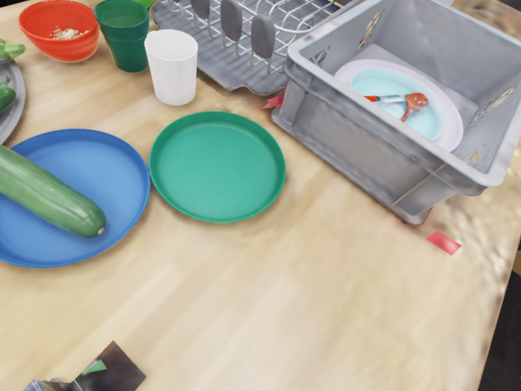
Question: Of the red bowl at column 81, row 17 and the green zucchini at column 39, row 190, which one is farther from the camera?
Answer: The red bowl.

Question: I need the width of the green plate at column 228, row 168. Measure in centimetres. A rough figure will do.
Answer: 19 cm.

Question: The white mug: how wide? Measure in centimetres. A rough figure will do.
Answer: 7 cm.

Question: Roughly how far is the white mug at column 170, row 62 from the red bowl at column 81, row 17 in the actual scene? Measure in centimetres. A rough figure will do.
Answer: 23 cm.

